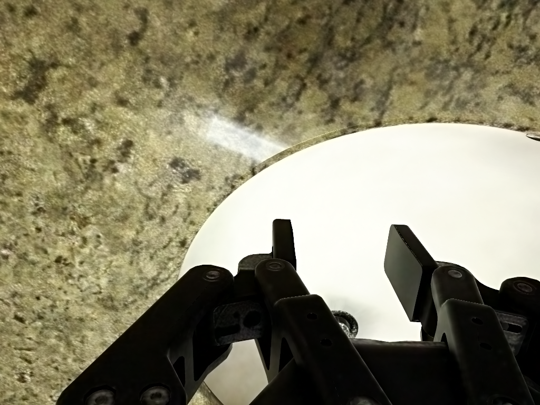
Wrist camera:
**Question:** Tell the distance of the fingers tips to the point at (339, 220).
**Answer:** About 26.3 centimeters

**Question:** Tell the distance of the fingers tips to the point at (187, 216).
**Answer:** About 12.9 centimeters

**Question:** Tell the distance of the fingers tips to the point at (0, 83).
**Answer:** About 21.3 centimeters

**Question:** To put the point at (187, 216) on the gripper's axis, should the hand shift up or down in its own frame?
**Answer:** Down

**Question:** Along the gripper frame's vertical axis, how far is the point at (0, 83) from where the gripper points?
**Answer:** 5.6 centimeters up

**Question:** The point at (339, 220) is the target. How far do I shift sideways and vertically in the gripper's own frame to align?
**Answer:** 4.5 centimeters right, 9.6 centimeters down

